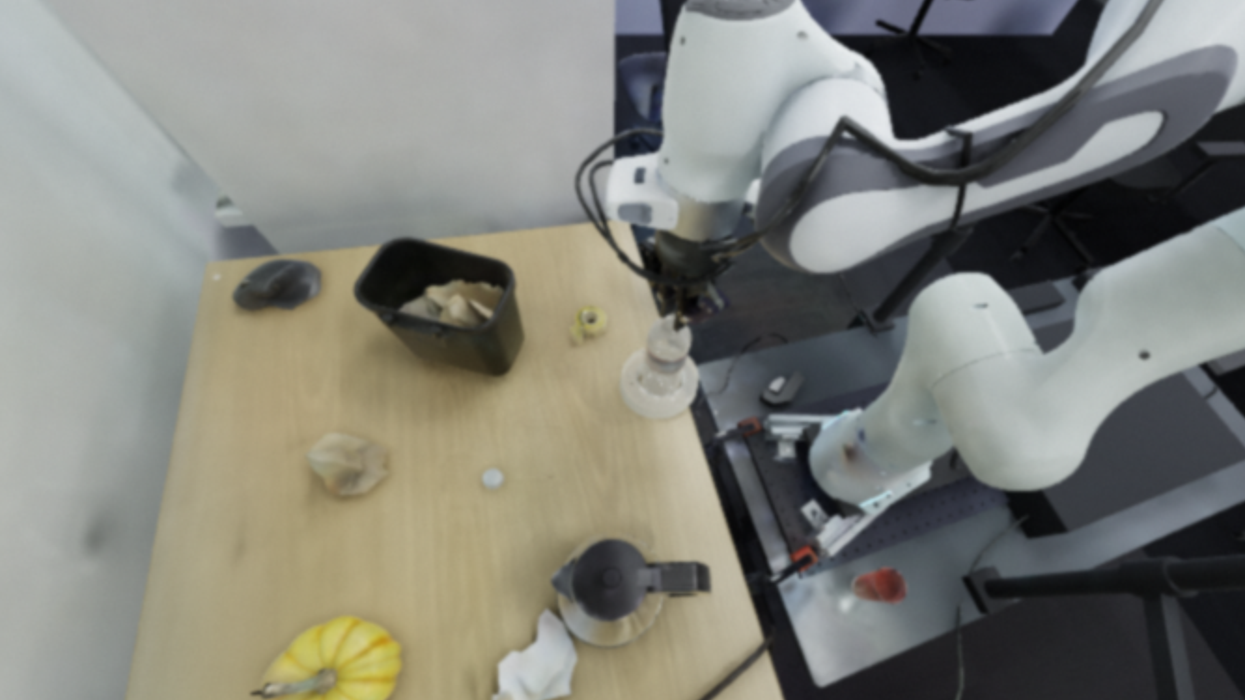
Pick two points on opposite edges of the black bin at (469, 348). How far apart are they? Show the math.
Physical size ≈ 18.2 cm
Edges: (426, 359), (455, 248)
Size in the image = √((455 − 426)² + (359 − 248)²) = 115 px
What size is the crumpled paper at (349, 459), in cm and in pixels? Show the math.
Physical size ≈ 9.4 cm
Edges: (328, 434), (371, 487)
Size in the image = √((371 − 328)² + (487 − 434)²) = 68 px
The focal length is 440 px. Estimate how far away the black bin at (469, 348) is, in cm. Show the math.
Distance from the camera = focal length × physical size / size in the image = 440 × 18.2 / 115 = 69.6 cm
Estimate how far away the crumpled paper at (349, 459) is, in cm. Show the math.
Distance from the camera = focal length × physical size / size in the image = 440 × 9.4 / 68 = 60.8 cm
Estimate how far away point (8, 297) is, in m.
0.553
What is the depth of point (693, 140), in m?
0.336
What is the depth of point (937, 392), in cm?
50.0
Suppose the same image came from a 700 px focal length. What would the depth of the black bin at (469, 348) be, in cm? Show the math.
Distance from the camera = focal length × physical size / size in the image = 700 × 18.2 / 115 = 110.8 cm
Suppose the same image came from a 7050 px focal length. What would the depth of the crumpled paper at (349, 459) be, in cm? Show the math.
Distance from the camera = focal length × physical size / size in the image = 7050 × 9.4 / 68 = 974.6 cm
